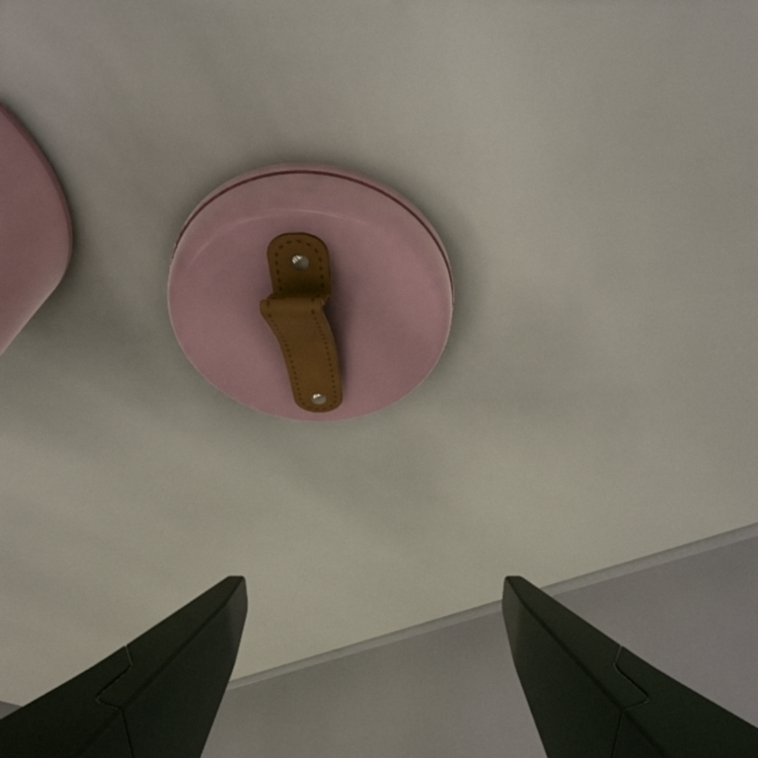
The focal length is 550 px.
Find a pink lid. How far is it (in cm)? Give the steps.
Location: (245, 285)
Edge pixels: (169, 274), (452, 309)
Apparent size = √((452 − 169)² + (309 − 274)²) = 285 px
Real size ≈ 10.0 cm
Distance from the camera = focal length × real size / apparent size = 550 × 10.0 / 285 = 19.3 cm
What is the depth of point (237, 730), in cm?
56.2
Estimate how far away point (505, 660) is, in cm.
43.8
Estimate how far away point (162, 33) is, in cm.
15.7
